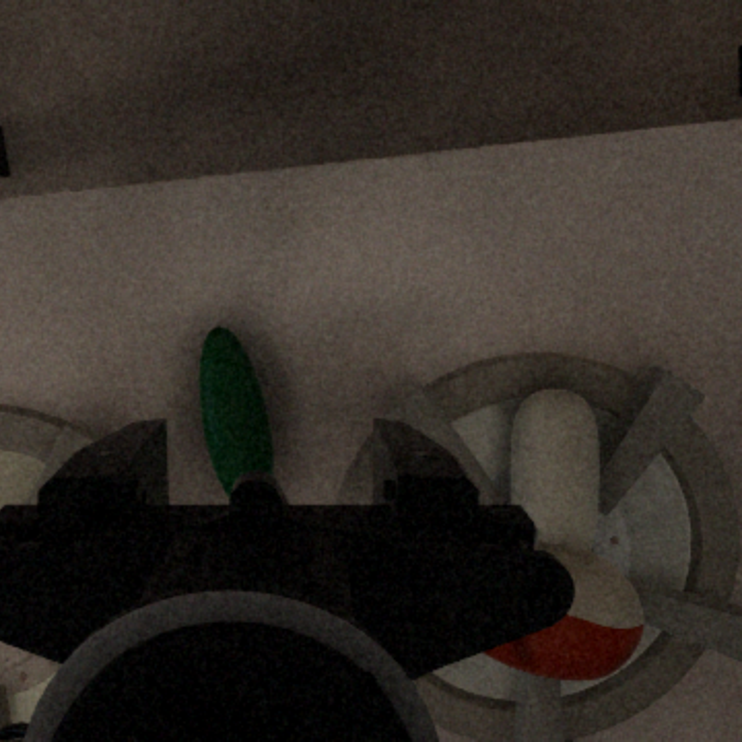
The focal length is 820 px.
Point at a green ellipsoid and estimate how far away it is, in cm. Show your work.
Position in the image: (225, 359)
Edge pixels: (202, 417), (265, 401)
Apparent span = sqrt((265 - 202)^2 + (417 - 401)^2) = 65 px
Real span: about 1.9 cm
Depth = focal length * real span / apparent span = 820 * 1.9 / 65 = 24.0 cm
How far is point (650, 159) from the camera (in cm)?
24.4
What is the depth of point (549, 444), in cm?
23.1
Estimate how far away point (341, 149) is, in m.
0.825
